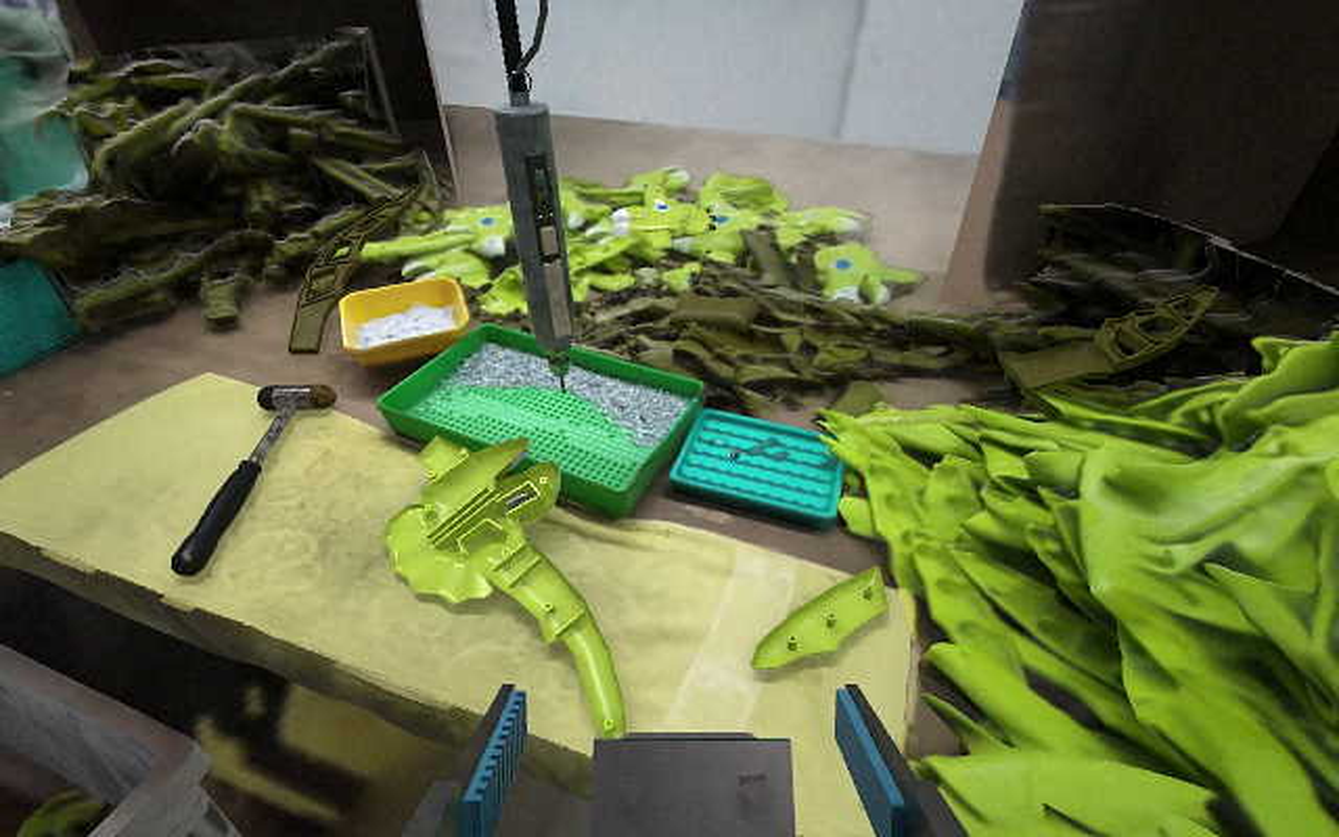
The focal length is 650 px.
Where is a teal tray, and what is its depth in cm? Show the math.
Location: (808, 486)
Endpoints: (682, 446), (841, 487)
Size in pixels = sqrt((841 - 682)**2 + (487 - 446)**2) = 164 px
Physical size ~ 13.0 cm
Depth = focal length * physical size / size in pixels = 650 * 13.0 / 164 = 51.5 cm
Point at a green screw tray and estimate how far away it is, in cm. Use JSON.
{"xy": [586, 448], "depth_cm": 53.9}
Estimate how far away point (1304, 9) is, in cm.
64.7
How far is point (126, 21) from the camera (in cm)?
117.7
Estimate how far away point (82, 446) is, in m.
0.554
